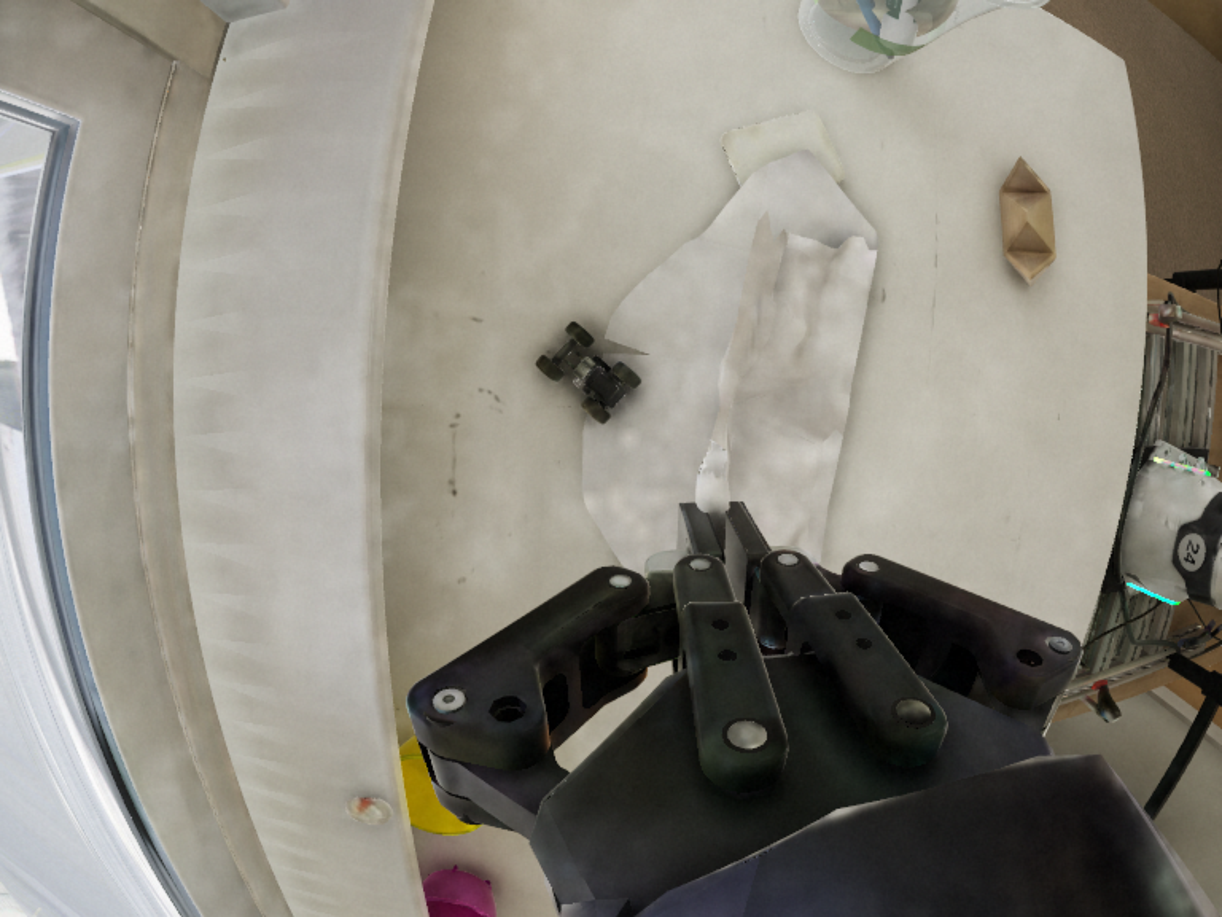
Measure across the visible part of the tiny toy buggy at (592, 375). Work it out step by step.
True size ≈ 3.2 cm
Endpoints: (560, 348), (620, 400)
Size in the image = √((620 - 560)² + (400 - 348)²) = 79 px
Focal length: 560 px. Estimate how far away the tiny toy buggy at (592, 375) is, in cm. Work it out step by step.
Distance = focal length · true size / size in the image = 560 · 3.2 / 79 = 22.7 cm
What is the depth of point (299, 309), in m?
0.157
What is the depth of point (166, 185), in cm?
13.5
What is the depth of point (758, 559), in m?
0.131
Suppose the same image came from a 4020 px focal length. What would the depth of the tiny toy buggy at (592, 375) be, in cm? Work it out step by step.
Distance = focal length · true size / size in the image = 4020 · 3.2 / 79 = 162.8 cm
